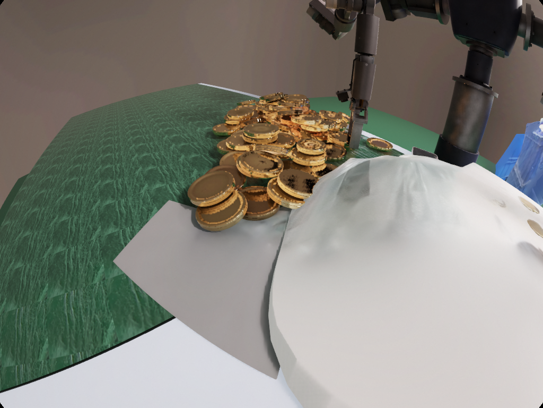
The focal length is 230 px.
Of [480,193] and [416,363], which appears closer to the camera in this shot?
[416,363]

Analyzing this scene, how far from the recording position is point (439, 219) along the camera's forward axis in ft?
0.673

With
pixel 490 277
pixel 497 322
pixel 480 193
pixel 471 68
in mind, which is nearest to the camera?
pixel 497 322

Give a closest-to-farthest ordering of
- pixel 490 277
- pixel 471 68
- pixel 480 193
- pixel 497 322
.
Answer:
pixel 497 322, pixel 490 277, pixel 480 193, pixel 471 68

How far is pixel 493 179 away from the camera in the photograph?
0.290m

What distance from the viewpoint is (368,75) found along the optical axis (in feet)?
1.268

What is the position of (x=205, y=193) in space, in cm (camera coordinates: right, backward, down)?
(-9.4, -32.2, -1.6)

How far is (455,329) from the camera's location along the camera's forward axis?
12.3 centimetres

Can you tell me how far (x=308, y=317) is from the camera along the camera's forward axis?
0.588 ft

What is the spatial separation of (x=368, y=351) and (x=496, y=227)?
20.6 centimetres

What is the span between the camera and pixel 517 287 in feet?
0.385

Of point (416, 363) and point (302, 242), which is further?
point (302, 242)

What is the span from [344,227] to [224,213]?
0.499 feet

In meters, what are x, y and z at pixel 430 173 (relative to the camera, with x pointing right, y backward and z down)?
(0.217, -0.262, -0.041)

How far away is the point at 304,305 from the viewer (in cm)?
19.2

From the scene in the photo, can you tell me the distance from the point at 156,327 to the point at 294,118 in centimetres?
48.3

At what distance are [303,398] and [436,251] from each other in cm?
17.7

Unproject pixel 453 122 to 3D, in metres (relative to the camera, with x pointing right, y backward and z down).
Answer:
(0.635, -0.601, -0.283)

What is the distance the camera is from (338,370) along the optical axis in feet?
0.442

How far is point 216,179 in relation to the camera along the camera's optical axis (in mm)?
344

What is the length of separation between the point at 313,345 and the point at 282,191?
0.223 m

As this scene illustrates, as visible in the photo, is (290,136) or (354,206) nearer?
(354,206)

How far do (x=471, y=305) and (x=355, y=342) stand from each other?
0.354 feet
